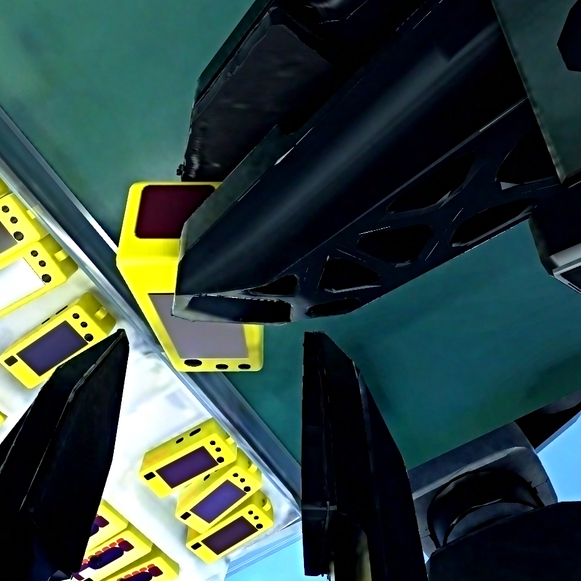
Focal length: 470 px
(1) Of the spot at 376,384 and the spot at 121,115, which has the smaller depth?
a) the spot at 376,384
b) the spot at 121,115
Solution: b
(2) Of the spot at 272,354 and the spot at 147,157, which has the smaller depth?
a) the spot at 147,157
b) the spot at 272,354
Solution: a
(3) Of the spot at 178,27 and the spot at 111,568, which has the smaller depth?
a) the spot at 111,568
b) the spot at 178,27
Solution: b
(4) Distance from the spot at 272,354 to the spot at 121,115?
a) 8.1 centimeters
b) 16.4 centimeters
c) 33.4 centimeters
d) 4.0 centimeters
Solution: b
(5) How far does the camera sit from the spot at 110,501?
a) 31.4 centimeters
b) 15.8 centimeters
Solution: a
